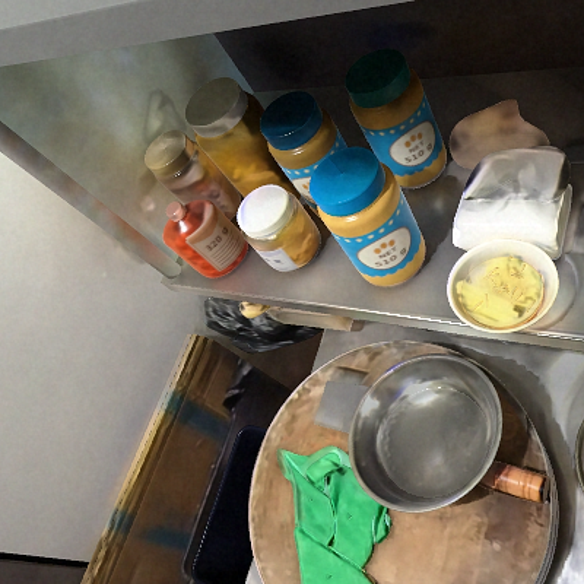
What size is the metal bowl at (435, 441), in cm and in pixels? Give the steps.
Real size: about 20.3 cm
Edges: (424, 355), (424, 512)
Size in the image = 512 - 355 = 157 px
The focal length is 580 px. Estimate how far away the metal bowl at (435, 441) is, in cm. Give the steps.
Depth = focal length * real size / size in the image = 580 * 20.3 / 157 = 75.0 cm
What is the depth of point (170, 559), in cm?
109.8
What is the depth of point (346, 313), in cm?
72.2
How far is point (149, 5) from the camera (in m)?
0.340
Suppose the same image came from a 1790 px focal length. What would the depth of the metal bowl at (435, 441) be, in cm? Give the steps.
Depth = focal length * real size / size in the image = 1790 * 20.3 / 157 = 231.4 cm
